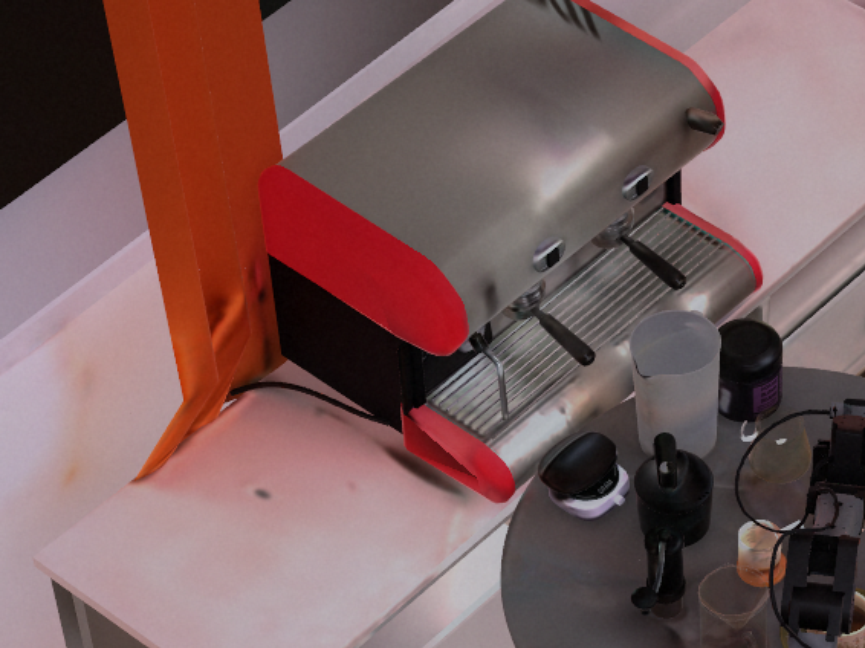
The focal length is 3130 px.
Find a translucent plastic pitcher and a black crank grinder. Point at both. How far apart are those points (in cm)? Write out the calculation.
Translucent plastic pitcher: at (690, 408), depth ≈ 456.8 cm
Black crank grinder: at (674, 494), depth ≈ 447.7 cm
Gap across the image ≈ 12.6 cm
Depth gap = 456.8 - 447.7 = 9.1 cm
Straight-line distance = √(gap across the image² + depth gap²) = √(12.6² + 9.1²) = 15.5 cm
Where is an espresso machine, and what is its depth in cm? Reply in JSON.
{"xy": [468, 230], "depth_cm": 450.4}
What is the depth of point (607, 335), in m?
4.797
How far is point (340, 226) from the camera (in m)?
4.526
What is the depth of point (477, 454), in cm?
463.8
